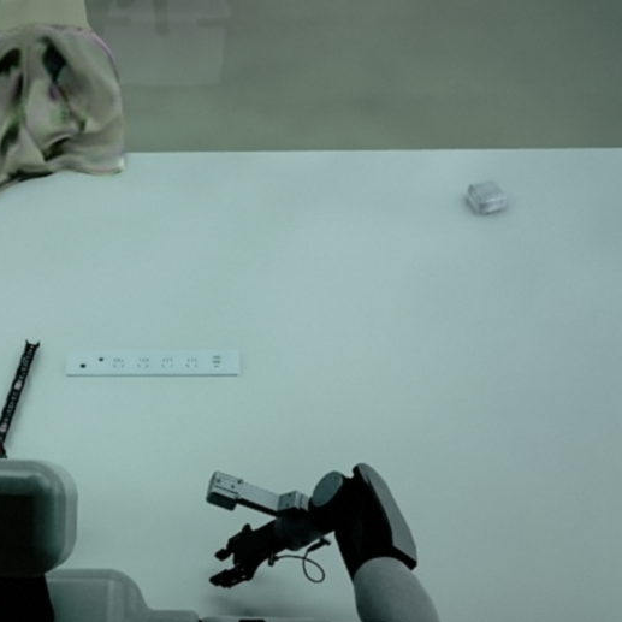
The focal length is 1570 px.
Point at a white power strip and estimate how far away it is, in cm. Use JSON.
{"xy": [114, 357], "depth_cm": 271.6}
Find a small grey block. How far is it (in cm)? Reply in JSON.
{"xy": [491, 194], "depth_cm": 294.9}
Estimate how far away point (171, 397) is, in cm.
264.9
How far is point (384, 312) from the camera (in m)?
2.780
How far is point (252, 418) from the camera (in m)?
2.609
